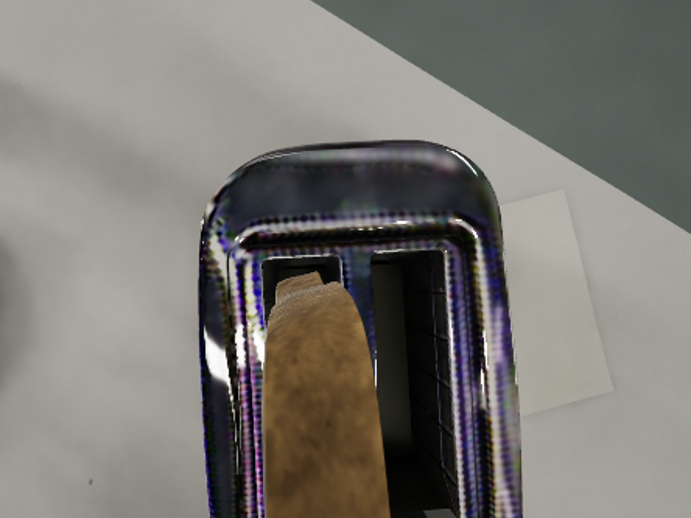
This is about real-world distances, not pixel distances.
<question>Now find how far the point at (246, 218) is from the point at (355, 338).</question>
<answer>15.7cm.</answer>
<question>Checking: how far is the point at (542, 336) from my camera right now?</question>
<answer>41.9cm.</answer>
<question>Please report how much more distance separates the camera from the point at (246, 218) than from the point at (327, 377).</question>
<answer>15.1cm.</answer>
<question>Using depth, how far is the point at (557, 122) from the point at (464, 72)?</question>
<answer>25.9cm.</answer>
